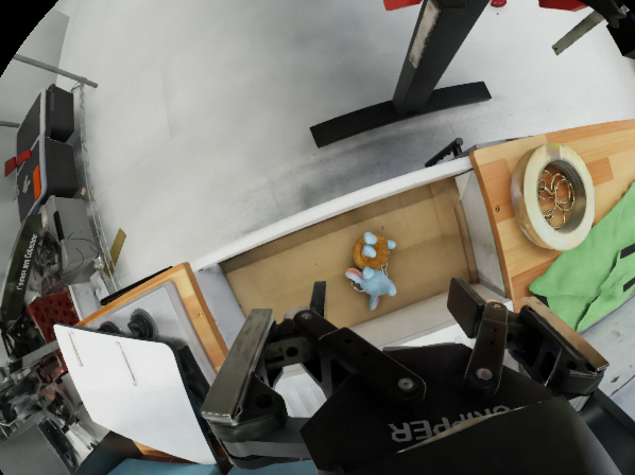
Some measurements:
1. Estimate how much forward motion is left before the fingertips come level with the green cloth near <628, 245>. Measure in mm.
59 millimetres
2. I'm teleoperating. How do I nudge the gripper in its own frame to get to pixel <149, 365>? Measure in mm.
left by 248 millimetres, down by 118 millimetres and forward by 33 millimetres
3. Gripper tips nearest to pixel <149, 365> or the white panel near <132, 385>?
pixel <149, 365>
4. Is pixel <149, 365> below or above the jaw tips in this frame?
below
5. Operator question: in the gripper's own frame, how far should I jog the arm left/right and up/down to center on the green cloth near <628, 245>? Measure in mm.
right by 371 millimetres and up by 24 millimetres
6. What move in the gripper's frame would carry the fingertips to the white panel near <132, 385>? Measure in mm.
left by 298 millimetres, down by 159 millimetres and forward by 30 millimetres
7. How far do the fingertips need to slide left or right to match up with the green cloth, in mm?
right by 371 millimetres
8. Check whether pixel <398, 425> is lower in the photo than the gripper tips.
yes
